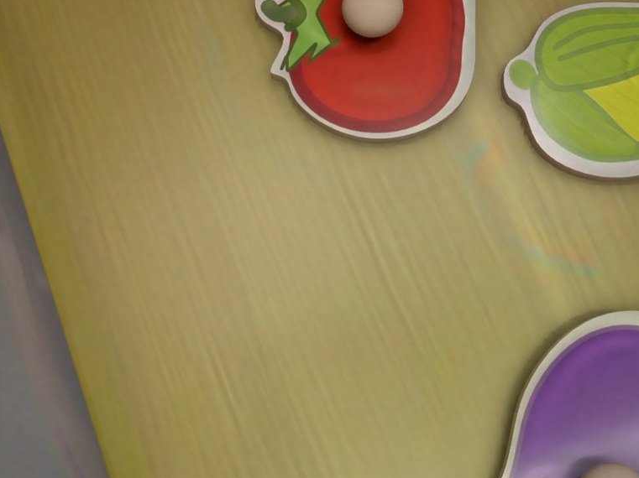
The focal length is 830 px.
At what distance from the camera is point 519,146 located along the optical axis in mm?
189

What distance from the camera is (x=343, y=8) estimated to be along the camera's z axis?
0.184 metres

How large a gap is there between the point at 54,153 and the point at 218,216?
0.134 feet

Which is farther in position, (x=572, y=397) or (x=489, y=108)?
(x=489, y=108)

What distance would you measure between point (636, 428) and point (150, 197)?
11.4 centimetres

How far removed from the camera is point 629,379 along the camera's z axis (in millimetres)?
170

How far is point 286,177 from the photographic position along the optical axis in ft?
0.618

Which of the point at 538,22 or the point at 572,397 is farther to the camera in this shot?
the point at 538,22

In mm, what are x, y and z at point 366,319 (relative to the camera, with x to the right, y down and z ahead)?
(10, 17, 181)

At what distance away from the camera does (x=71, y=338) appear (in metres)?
0.182

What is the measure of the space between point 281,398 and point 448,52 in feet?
0.282

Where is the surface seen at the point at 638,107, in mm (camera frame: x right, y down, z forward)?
(71, -29, 186)

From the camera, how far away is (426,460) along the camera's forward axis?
175mm

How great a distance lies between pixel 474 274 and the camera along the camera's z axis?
183 millimetres

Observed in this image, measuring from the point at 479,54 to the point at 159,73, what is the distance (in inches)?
2.93

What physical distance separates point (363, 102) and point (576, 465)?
0.089 metres

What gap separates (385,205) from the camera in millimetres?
186

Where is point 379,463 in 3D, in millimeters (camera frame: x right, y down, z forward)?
(13, 47, 175)

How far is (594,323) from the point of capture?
0.172 meters
